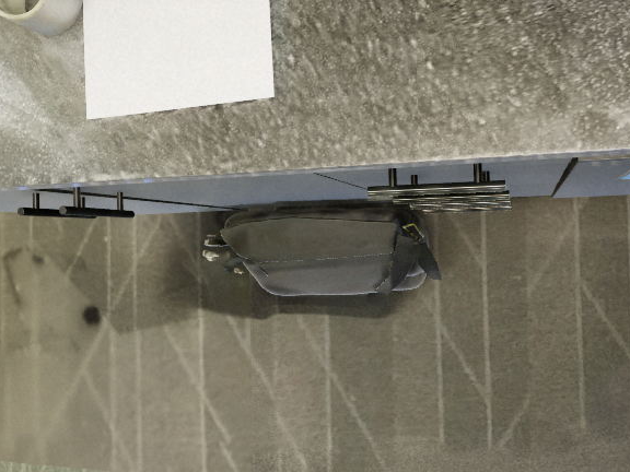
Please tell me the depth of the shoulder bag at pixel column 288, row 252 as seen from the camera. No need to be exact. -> about 4 ft
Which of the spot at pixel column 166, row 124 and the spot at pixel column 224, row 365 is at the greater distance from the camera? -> the spot at pixel column 224, row 365
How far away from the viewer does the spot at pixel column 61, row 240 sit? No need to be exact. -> about 6 ft
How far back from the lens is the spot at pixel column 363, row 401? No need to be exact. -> about 5 ft
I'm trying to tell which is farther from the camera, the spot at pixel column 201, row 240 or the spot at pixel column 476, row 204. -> the spot at pixel column 201, row 240
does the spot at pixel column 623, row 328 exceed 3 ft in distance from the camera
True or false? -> true
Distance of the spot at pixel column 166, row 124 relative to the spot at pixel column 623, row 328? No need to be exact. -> about 4 ft
